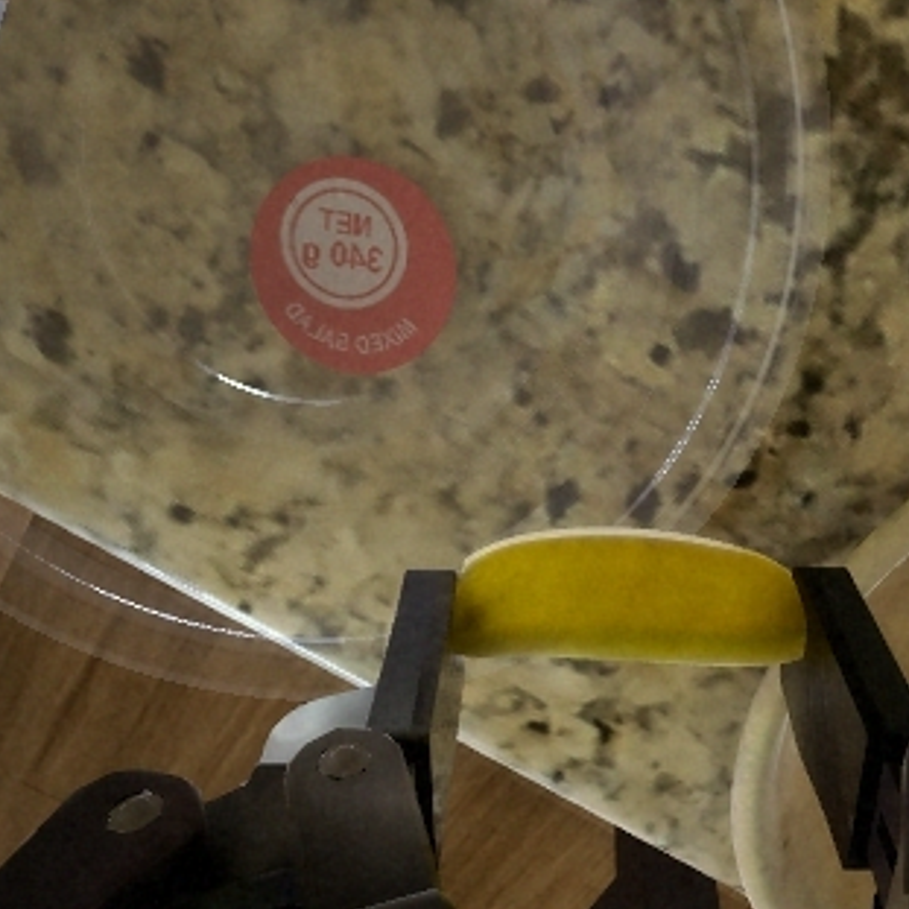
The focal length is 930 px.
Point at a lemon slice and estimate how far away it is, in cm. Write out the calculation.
Pixel: (588, 597)
Opposite edges: (456, 588), (800, 601)
Size in pixels = sqrt((800 - 456)^2 + (601 - 588)^2) = 344 px
True size: about 4.8 cm
Depth = focal length * true size / size in pixels = 930 * 4.8 / 344 = 13.0 cm
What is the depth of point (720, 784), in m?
0.292
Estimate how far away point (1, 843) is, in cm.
158.0
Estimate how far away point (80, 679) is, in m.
1.419
